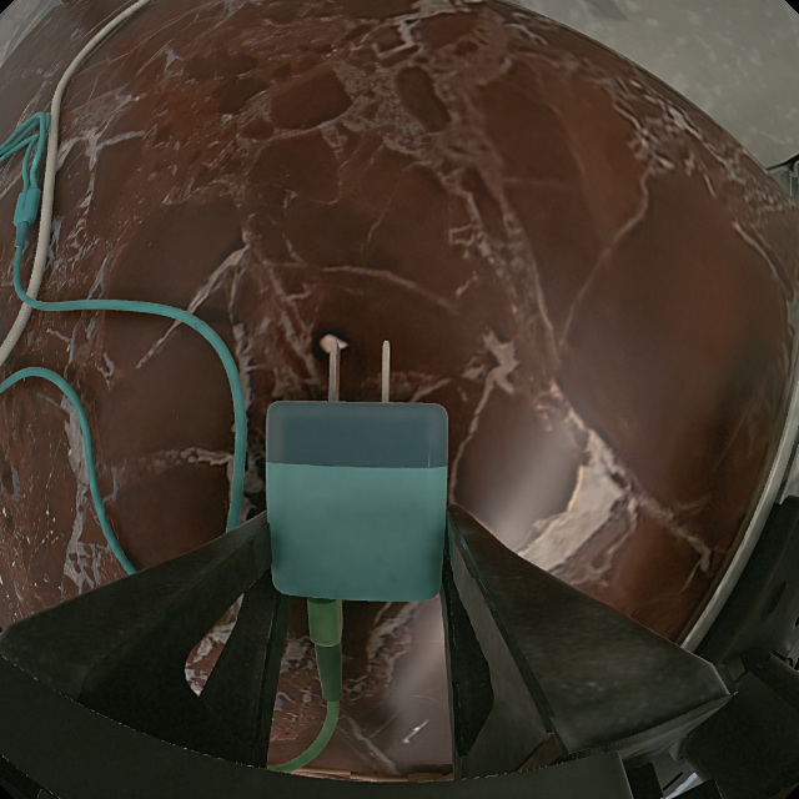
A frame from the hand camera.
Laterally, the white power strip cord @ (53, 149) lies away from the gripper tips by 0.18 m left.
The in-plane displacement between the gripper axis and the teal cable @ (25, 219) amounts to 0.17 m left and 0.11 m up.
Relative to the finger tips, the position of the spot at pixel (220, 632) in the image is lower.
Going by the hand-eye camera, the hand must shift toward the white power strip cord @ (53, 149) up.
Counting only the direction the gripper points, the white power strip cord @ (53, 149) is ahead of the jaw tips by 0.07 m.
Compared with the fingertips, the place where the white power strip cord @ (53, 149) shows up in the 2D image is higher.
